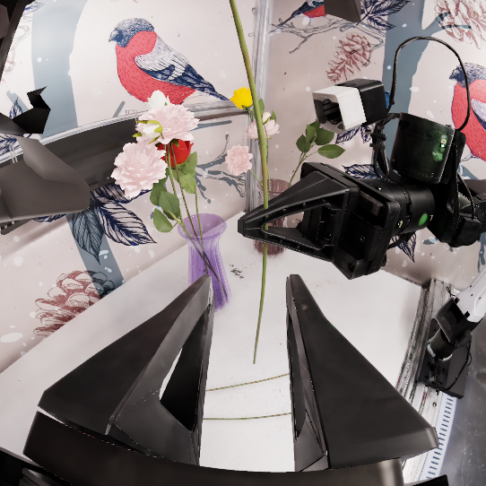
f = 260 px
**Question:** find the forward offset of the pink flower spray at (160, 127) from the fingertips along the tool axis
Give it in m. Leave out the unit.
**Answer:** 0.209

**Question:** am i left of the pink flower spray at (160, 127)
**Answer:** No.

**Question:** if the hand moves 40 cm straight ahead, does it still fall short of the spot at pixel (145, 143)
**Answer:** No.

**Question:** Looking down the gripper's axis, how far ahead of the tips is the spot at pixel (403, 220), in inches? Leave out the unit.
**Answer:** 4.6

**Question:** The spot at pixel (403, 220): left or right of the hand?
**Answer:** right

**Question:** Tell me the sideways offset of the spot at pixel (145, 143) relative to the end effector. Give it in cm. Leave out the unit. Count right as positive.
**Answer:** -16.8

